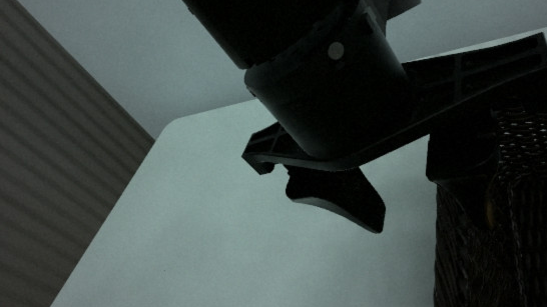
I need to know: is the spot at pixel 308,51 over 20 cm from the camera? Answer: no
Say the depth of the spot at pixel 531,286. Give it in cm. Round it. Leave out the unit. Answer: 26
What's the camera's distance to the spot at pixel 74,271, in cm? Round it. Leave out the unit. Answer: 55
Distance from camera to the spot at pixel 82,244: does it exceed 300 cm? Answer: no
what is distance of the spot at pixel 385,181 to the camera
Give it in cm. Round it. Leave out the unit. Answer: 39
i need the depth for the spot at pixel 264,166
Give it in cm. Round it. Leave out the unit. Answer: 20
